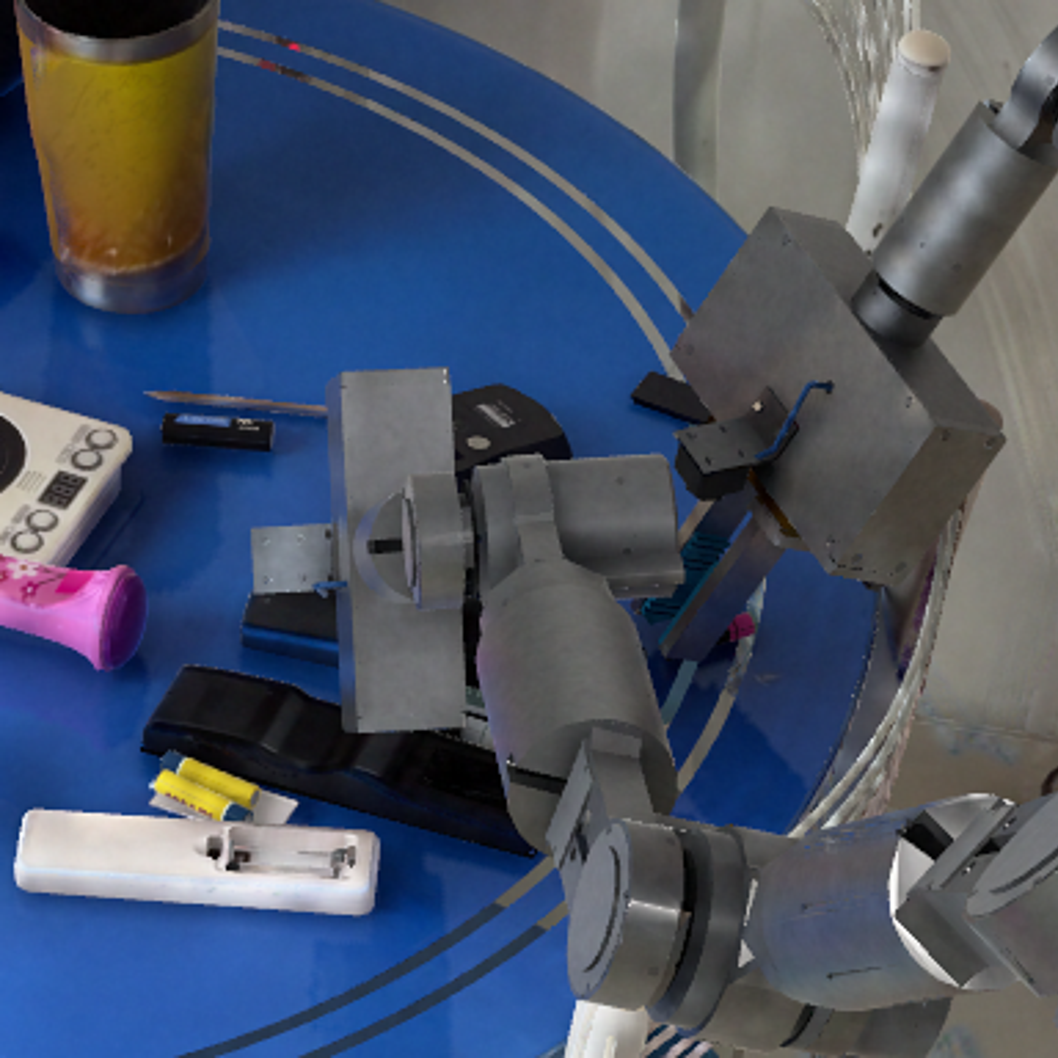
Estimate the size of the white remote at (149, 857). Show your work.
True span ≈ 14.6 cm
Edges: (19, 848), (376, 874)
Span in the image = √((376 - 19)² + (874 - 848)²) = 358 px
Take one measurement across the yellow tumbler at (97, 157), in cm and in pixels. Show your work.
True span ≈ 7.9 cm
Edges: (36, 157), (212, 157)
Span in the image = 212 - 36 = 176 px
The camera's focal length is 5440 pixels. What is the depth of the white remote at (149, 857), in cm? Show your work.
Distance from the camera = focal length · true span / span in the image = 5440 · 14.6 / 358 = 221.9 cm
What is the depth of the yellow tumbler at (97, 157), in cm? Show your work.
Distance from the camera = focal length · true span / span in the image = 5440 · 7.9 / 176 = 244.2 cm
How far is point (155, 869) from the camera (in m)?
2.207
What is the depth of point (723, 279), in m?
2.306
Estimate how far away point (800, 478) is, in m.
2.259
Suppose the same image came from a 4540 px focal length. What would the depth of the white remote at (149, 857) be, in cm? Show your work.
Distance from the camera = focal length · true span / span in the image = 4540 · 14.6 / 358 = 185.2 cm
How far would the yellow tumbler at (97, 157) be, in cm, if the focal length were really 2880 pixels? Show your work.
Distance from the camera = focal length · true span / span in the image = 2880 · 7.9 / 176 = 129.3 cm
